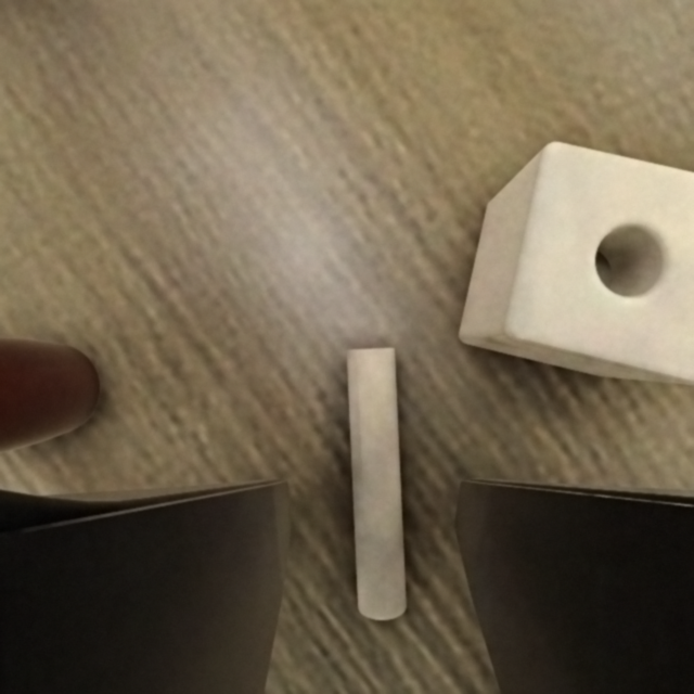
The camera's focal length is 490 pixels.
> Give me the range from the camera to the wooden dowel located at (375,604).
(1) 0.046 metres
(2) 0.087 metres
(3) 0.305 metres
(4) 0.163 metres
2
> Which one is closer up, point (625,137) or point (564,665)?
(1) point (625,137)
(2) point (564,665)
2
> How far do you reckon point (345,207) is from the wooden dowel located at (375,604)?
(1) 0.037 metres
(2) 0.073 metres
2
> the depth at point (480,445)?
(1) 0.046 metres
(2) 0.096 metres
2
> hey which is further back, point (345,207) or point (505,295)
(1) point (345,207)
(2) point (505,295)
1
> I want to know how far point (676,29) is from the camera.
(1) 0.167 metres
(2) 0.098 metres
2
